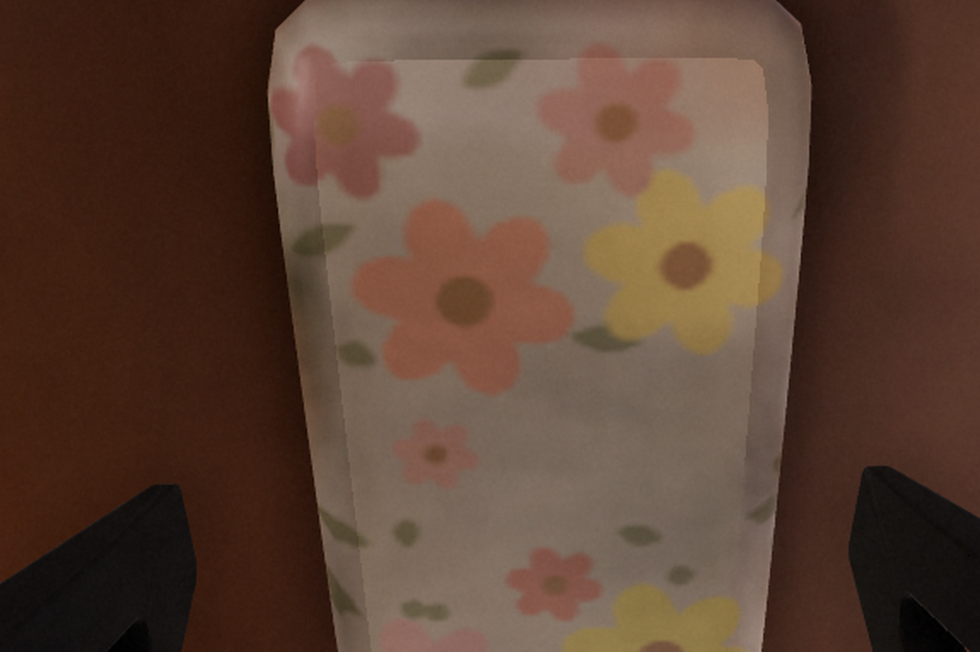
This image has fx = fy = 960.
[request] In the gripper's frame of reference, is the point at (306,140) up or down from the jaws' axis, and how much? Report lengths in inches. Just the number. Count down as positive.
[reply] -1.8
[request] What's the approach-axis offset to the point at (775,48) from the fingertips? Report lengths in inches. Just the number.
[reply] 0.2
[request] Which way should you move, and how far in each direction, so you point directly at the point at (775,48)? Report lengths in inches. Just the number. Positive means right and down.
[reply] 1.0, -2.1
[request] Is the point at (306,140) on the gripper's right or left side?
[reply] left
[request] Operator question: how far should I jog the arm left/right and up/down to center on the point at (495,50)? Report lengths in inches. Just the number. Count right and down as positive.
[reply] -0.1, -2.2
